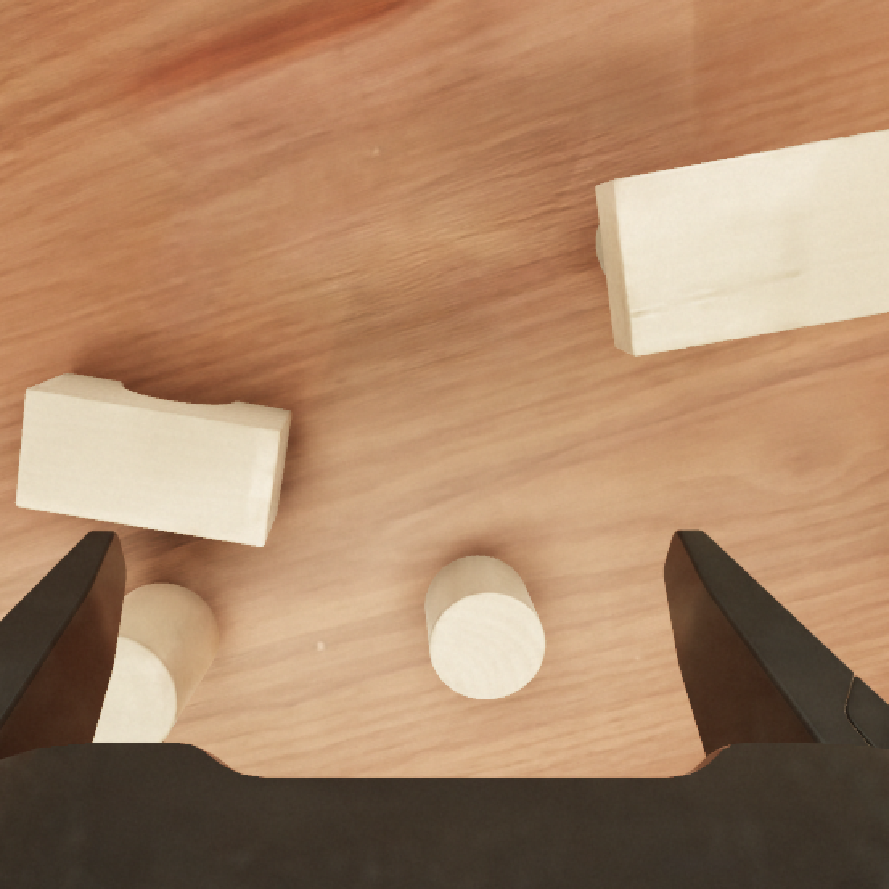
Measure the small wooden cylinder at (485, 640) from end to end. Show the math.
Actual size ~ 3.9 cm
Edges: (477, 556), (492, 698)
Size in pixels = sqrt((492 - 477)**2 + (698 - 556)**2) = 143 px
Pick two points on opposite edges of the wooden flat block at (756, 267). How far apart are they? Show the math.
Actual size ~ 2.9 cm
Edges: (737, 157), (768, 332)
Size in pixels = sqrt((768 - 737)**2 + (332 - 157)**2) = 178 px
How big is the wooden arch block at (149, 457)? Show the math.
Actual size ~ 6.2 cm
Edges: (22, 436), (281, 479)
Size in pixels = sqrt((281 - 22)**2 + (479 - 436)**2) = 263 px
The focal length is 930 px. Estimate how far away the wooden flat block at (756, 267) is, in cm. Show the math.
Depth = focal length * actual size / size in pixels = 930 * 2.9 / 178 = 15.2 cm
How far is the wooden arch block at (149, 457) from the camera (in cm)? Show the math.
Depth = focal length * actual size / size in pixels = 930 * 6.2 / 263 = 21.9 cm
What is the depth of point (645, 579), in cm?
25.7
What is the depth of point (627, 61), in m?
0.23
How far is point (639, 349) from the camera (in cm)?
15.6
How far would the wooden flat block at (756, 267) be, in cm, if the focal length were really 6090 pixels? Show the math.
Depth = focal length * actual size / size in pixels = 6090 * 2.9 / 178 = 99.2 cm
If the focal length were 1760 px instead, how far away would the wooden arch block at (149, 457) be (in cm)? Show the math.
Depth = focal length * actual size / size in pixels = 1760 * 6.2 / 263 = 41.5 cm
